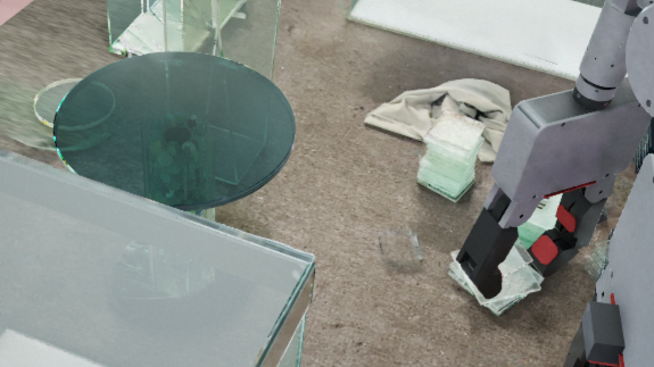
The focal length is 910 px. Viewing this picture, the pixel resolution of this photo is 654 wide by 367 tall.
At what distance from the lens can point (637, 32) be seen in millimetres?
489

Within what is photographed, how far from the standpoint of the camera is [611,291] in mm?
734

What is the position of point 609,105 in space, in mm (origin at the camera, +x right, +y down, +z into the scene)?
(302, -84, 971)

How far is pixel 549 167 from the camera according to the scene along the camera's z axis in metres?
0.99

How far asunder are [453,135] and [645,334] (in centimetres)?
68.0

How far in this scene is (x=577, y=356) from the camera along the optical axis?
2.661 feet

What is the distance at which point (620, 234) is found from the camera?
2.372ft

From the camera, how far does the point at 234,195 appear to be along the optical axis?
3.045ft

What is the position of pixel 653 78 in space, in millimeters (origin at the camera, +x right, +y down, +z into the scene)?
(175, -56, 485)

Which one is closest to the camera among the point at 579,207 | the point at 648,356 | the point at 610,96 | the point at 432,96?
the point at 648,356

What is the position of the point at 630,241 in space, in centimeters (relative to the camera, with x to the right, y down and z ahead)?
(23.2, 4.4, 69.4)

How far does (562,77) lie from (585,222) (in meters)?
0.51

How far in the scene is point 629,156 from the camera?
106.0 centimetres

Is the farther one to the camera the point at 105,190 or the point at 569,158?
the point at 569,158

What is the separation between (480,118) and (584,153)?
42.1 centimetres

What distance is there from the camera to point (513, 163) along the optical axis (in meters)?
0.98

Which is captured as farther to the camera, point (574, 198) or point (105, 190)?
point (574, 198)

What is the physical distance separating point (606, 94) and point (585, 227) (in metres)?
0.23

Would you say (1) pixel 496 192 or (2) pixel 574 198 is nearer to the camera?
(1) pixel 496 192

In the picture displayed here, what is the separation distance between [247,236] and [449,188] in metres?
0.54

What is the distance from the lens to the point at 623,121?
100.1cm

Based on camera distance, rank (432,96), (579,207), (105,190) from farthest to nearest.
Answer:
1. (432,96)
2. (579,207)
3. (105,190)

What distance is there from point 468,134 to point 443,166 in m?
0.06
